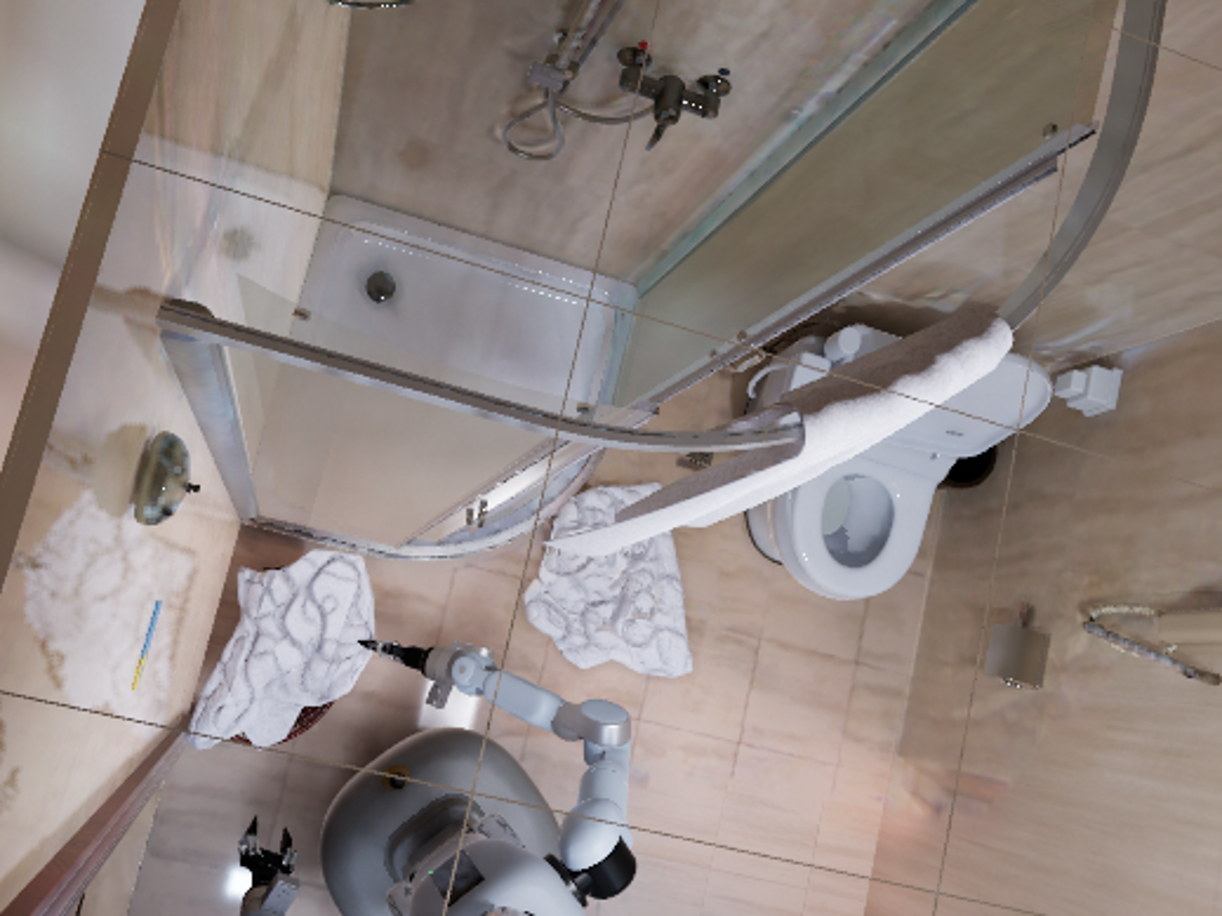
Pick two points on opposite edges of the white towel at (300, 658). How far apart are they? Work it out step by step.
Physical size ~ 30.0 cm
Endpoints: (231, 636), (357, 677)
Size in pixels = sqrt((357 - 231)**2 + (677 - 636)**2) = 133 px
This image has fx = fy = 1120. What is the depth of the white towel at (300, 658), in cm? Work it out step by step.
Distance from the camera = focal length * physical size / size in pixels = 1120 * 30.0 / 133 = 252.6 cm
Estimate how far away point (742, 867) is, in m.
3.169
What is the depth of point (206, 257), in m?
1.127
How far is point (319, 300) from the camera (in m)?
2.929
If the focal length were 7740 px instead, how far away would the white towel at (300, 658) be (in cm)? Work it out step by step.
Distance from the camera = focal length * physical size / size in pixels = 7740 * 30.0 / 133 = 1745.9 cm
